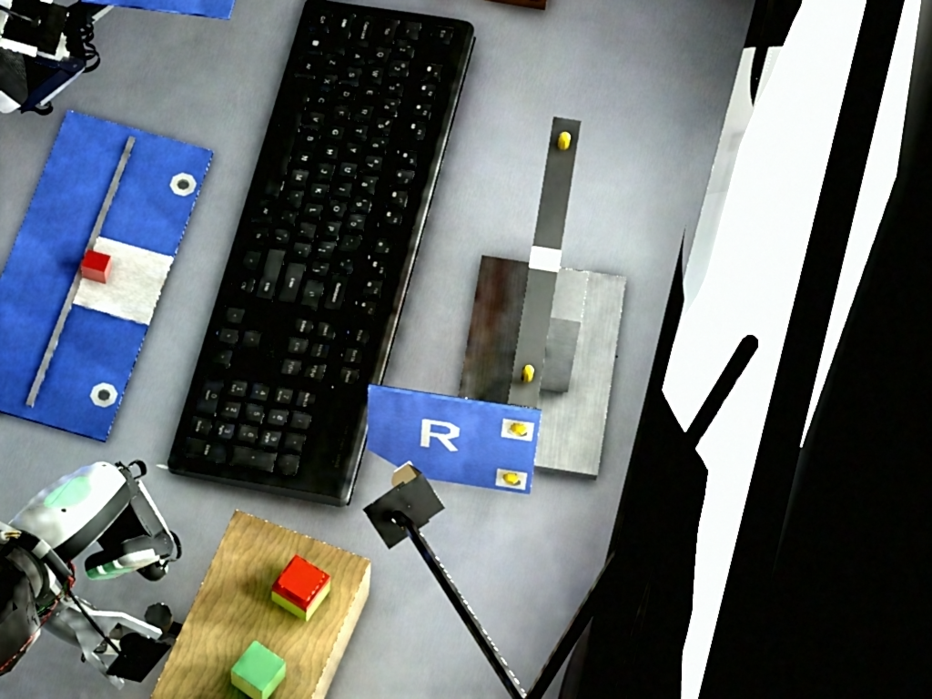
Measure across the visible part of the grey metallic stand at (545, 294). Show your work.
Physical size ~ 11.9 cm
Endpoints: (476, 284), (621, 305)
Size in pixels = sqrt((621 - 476)**2 + (305 - 284)**2) = 147 px
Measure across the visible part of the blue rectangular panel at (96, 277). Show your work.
Physical size ~ 12.9 cm
Endpoints: (12, 246), (157, 300)
Size in pixels = sqrt((157 - 12)**2 + (300 - 246)**2) = 155 px
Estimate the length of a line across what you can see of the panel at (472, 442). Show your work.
Physical size ~ 13.0 cm
Endpoints: (367, 426), (536, 452)
Size in pixels = sqrt((536 - 367)**2 + (452 - 426)**2) = 171 px
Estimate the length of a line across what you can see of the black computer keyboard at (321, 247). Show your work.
Physical size ~ 15.2 cm
Endpoints: (238, 225), (413, 272)
Size in pixels = sqrt((413 - 238)**2 + (272 - 225)**2) = 181 px
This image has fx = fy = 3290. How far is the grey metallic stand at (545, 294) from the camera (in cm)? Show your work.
Depth = focal length * physical size / size in pixels = 3290 * 11.9 / 147 = 266.3 cm
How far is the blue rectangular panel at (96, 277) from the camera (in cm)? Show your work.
Depth = focal length * physical size / size in pixels = 3290 * 12.9 / 155 = 273.8 cm
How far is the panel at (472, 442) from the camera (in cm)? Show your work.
Depth = focal length * physical size / size in pixels = 3290 * 13.0 / 171 = 250.1 cm
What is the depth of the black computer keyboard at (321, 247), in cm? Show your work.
Depth = focal length * physical size / size in pixels = 3290 * 15.2 / 181 = 276.3 cm
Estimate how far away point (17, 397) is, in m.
2.63
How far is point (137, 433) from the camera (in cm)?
263.2
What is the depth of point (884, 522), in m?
1.25
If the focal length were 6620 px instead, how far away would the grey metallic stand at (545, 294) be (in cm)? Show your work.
Depth = focal length * physical size / size in pixels = 6620 * 11.9 / 147 = 535.9 cm
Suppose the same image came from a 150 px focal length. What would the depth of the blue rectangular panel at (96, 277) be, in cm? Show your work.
Depth = focal length * physical size / size in pixels = 150 * 12.9 / 155 = 12.5 cm
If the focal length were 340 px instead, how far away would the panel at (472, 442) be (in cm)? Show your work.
Depth = focal length * physical size / size in pixels = 340 * 13.0 / 171 = 25.8 cm
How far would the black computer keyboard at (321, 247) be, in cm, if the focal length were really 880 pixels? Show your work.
Depth = focal length * physical size / size in pixels = 880 * 15.2 / 181 = 73.9 cm
